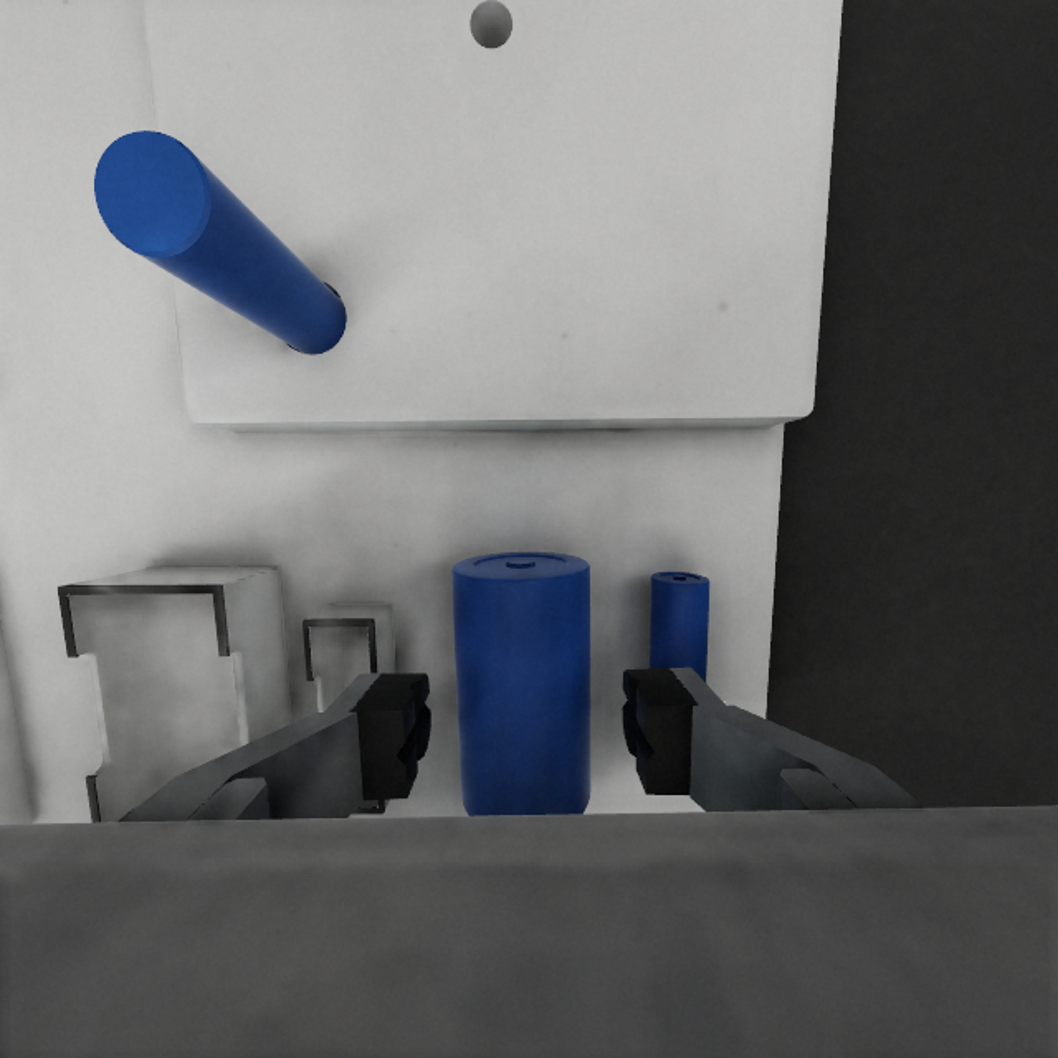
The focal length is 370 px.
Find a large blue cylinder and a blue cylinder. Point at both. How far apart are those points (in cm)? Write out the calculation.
Large blue cylinder: pixel (536, 762), depth: about 7.7 cm
Blue cylinder: pixel (276, 293), depth: about 6.6 cm
Offset in the image plane: about 10.3 cm
Depth offset = 7.7 - 6.6 = 1.1 cm
Total distance = sqrt(offset in the image plane^2 + depth offset^2) = sqrt(10.3^2 + 1.1^2) = 10.4 cm
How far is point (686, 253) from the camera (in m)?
0.084
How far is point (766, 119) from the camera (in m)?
0.081
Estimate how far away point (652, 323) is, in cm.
8.6
